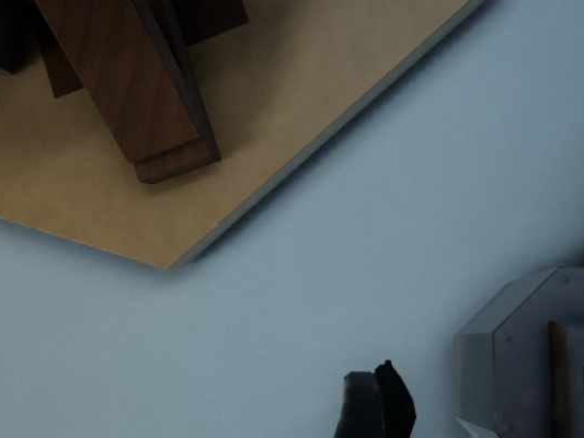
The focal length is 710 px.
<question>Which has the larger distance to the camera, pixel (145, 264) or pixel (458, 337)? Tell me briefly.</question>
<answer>My answer is pixel (145, 264).</answer>
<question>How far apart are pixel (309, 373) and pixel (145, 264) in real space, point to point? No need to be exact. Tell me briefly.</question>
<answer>Close to 5 cm.</answer>
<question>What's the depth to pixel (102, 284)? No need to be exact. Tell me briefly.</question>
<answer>Maybe 17 cm.</answer>
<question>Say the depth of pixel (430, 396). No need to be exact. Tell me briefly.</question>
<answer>15 cm from the camera.</answer>
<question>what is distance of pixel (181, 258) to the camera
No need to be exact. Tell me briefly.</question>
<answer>I'd say 15 cm.</answer>
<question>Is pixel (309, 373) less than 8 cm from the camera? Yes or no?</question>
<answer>no</answer>
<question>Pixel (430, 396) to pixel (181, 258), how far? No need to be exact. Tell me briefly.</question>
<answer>Somewhere around 6 cm.</answer>
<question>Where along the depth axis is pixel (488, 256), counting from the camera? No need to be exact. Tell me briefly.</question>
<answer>About 15 cm.</answer>
